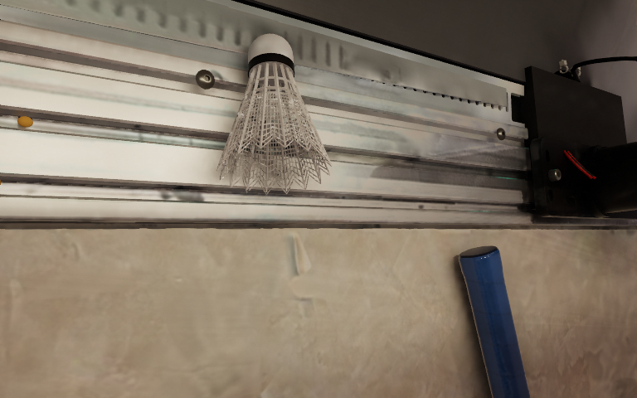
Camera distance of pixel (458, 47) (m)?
0.425
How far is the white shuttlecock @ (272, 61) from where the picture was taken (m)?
0.283
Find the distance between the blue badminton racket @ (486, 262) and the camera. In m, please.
0.371
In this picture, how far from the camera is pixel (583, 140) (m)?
0.518
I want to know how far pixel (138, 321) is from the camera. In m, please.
0.250
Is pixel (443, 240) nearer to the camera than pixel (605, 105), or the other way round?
pixel (443, 240)
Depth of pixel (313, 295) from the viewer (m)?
0.312
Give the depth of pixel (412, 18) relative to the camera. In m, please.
0.395
